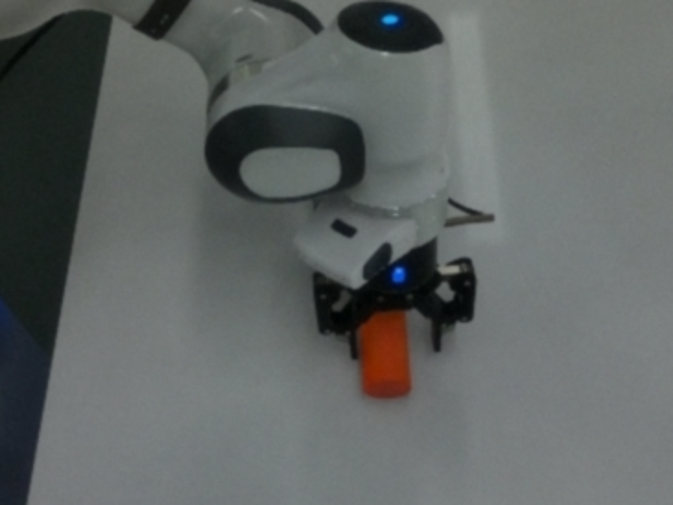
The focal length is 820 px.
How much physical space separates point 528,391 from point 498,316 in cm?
8.3

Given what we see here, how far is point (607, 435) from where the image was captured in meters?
0.759

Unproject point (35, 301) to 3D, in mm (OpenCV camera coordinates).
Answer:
(-670, 109, 1790)

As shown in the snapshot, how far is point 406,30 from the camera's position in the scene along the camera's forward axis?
0.541 m

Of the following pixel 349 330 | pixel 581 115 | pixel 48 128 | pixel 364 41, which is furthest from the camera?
pixel 48 128

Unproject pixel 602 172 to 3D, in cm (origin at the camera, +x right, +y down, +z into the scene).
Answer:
(28.8, -8.7, 91.7)

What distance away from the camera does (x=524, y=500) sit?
73.3 centimetres

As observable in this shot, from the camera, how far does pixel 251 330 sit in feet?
2.773

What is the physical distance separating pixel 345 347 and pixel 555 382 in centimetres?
20.2

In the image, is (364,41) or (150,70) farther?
(150,70)

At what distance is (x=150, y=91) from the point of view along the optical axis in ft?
3.431

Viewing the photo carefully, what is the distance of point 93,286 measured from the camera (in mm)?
891

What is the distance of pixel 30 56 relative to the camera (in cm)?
222.8

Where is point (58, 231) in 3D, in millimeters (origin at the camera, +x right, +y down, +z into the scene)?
(-655, -50, 1890)

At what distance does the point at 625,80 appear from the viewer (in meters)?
0.985

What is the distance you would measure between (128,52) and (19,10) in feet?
2.057

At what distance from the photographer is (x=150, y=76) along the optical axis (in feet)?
3.479

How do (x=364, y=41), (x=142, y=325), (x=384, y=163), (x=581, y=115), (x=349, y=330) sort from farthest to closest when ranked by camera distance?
(x=581, y=115), (x=142, y=325), (x=349, y=330), (x=384, y=163), (x=364, y=41)

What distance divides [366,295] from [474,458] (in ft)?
0.595

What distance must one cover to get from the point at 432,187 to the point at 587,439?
1.000 feet

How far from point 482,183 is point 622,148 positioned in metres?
0.159

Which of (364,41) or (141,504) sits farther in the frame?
(141,504)

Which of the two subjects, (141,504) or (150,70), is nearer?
(141,504)
